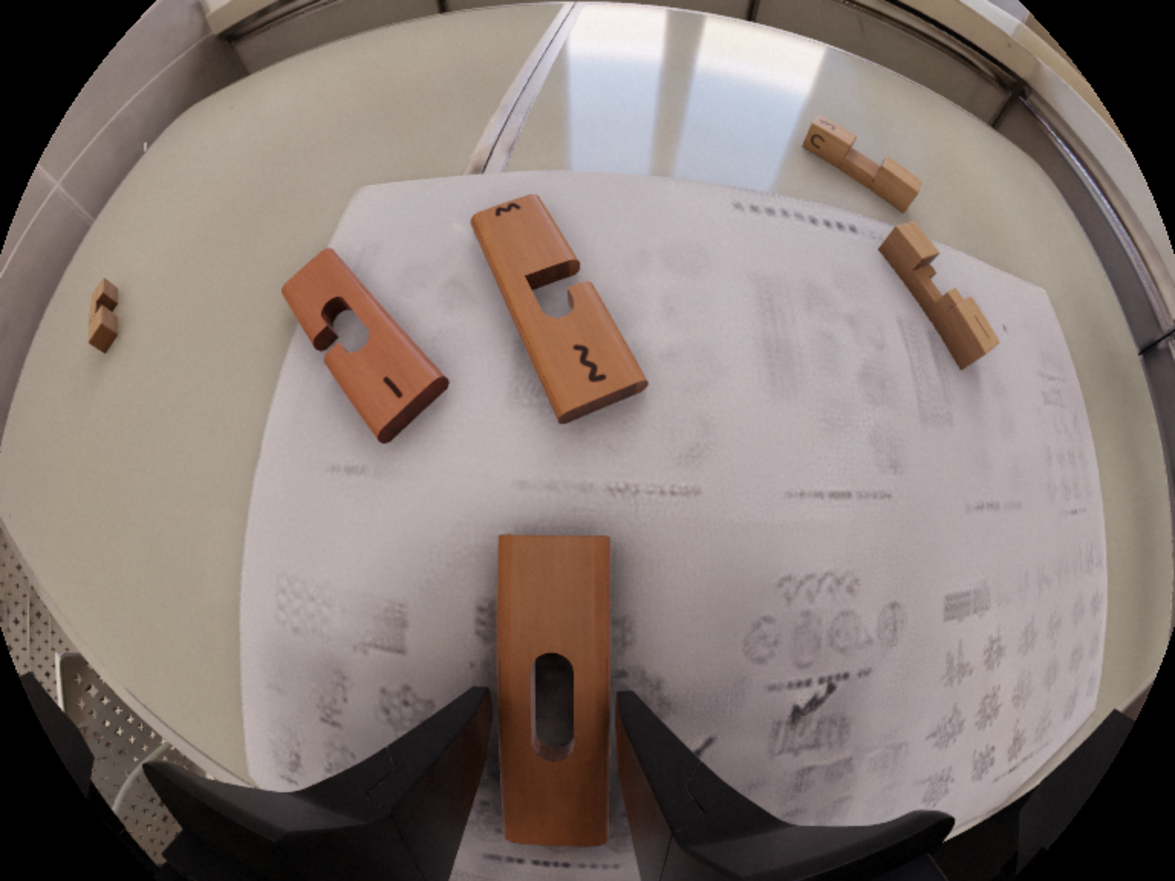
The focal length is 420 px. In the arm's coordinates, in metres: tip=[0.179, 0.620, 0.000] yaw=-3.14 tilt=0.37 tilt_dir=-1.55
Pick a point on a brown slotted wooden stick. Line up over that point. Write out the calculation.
Brown slotted wooden stick: pixel (397, 393)
Spot straight below the gripper: (555, 693)
Error right in the image ≈ -0.049 m
Error up in the image ≈ 0.085 m
Image right, in the arm's axes = (cos(yaw), sin(yaw)) = (cos(-3.14), sin(-3.14)) = (-1.000, -0.002)
Image up, in the arm's axes = (-sin(yaw), cos(yaw)) = (0.002, -1.000)
Move = error right × image right + error up × image up = -0.049 × (-1.000, -0.002) + 0.085 × (0.002, -1.000) = (0.049, -0.085) m
Goal = tip + move = (0.179, 0.620) + (0.049, -0.085) = (0.228, 0.535) m
Length of the move = √(0.049² + (-0.085)²) = 0.098 m
Lined up before moving (within 0.02 m)? 0.098 ≥ 0.02, so no
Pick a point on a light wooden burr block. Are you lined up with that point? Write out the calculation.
Light wooden burr block: pixel (897, 185)
Spot straight below the gripper: (555, 693)
Error right in the image ≈ 0.169 m
Error up in the image ≈ 0.208 m
Image right, in the arm's axes = (cos(yaw), sin(yaw)) = (cos(-3.14), sin(-3.14)) = (-1.000, -0.002)
Image up, in the arm's axes = (-sin(yaw), cos(yaw)) = (0.002, -1.000)
Move = error right × image right + error up × image up = 0.169 × (-1.000, -0.002) + 0.208 × (0.002, -1.000) = (-0.169, -0.208) m
Goal = tip + move = (0.179, 0.620) + (-0.169, -0.208) = (0.010, 0.412) m
Length of the move = √((-0.169)² + (-0.208)²) = 0.268 m
Lined up (within 0.02 m)? 0.268 ≥ 0.02, so no
